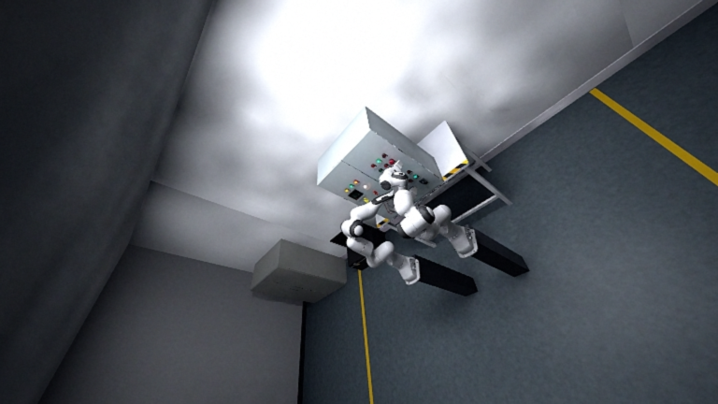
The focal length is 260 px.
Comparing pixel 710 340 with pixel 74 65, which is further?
pixel 710 340

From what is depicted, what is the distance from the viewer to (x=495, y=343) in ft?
7.361

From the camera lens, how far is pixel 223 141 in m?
2.513

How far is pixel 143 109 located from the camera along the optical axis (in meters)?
1.349

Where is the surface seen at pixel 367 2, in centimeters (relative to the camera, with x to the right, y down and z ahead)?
(6.1, -136.4, 178.3)

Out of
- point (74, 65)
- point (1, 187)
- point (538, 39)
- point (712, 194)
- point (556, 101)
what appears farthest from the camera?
point (556, 101)

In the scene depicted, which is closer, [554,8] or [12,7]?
[12,7]

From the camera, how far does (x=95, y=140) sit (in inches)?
37.57

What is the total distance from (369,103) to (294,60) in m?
0.707

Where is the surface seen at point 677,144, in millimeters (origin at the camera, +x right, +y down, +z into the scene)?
(2243, -405, 1838)

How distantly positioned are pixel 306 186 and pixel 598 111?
2.905 metres

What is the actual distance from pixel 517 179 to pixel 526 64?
3.412ft

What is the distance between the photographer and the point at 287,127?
8.061 ft

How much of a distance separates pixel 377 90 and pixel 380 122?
478 mm

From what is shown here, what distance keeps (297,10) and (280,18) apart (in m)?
0.135

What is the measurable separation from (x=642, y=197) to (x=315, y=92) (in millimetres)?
2596

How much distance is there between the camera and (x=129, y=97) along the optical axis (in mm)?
1078

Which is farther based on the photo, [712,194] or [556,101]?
[556,101]

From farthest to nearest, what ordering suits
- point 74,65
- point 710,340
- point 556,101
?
point 556,101
point 710,340
point 74,65

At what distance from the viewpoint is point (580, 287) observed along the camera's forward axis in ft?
6.414

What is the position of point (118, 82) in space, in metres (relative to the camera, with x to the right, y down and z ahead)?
(-0.839, -0.415, 0.909)

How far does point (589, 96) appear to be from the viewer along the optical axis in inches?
94.66

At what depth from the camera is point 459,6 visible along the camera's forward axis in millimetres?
1844
